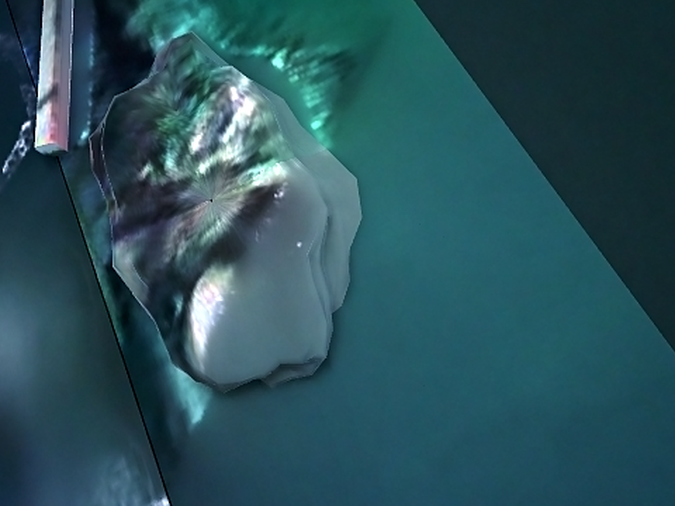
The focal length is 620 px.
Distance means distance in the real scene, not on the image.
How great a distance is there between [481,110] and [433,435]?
28.3 cm

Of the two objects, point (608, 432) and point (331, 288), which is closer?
point (608, 432)

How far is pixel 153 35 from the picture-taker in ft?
2.171

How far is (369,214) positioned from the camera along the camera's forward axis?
1.805 feet

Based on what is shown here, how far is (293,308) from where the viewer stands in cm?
51.6

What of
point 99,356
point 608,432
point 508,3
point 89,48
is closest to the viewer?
point 608,432

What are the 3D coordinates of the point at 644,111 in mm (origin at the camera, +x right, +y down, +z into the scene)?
(623, -289, 1298)

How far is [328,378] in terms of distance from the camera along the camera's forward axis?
51.4 centimetres

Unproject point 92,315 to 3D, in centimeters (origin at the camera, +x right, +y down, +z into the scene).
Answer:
(-23.7, 6.1, 58.2)

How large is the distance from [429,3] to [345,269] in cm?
114.5

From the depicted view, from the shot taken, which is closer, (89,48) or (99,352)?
(99,352)

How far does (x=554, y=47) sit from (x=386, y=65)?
938mm

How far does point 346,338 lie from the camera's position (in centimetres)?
52.1

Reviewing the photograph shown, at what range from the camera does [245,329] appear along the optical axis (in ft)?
1.691

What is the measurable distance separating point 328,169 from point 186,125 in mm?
149

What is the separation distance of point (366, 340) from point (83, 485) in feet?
0.919

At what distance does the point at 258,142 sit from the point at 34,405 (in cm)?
32.5

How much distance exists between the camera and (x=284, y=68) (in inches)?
24.19

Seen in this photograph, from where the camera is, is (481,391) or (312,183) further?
(312,183)

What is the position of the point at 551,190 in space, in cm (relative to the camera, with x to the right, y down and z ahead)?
(17.7, -5.2, 52.5)

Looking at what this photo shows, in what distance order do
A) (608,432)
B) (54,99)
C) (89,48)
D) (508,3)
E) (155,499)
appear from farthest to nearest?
(508,3)
(89,48)
(54,99)
(155,499)
(608,432)

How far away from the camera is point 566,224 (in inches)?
20.27

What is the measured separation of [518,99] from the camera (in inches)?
53.54
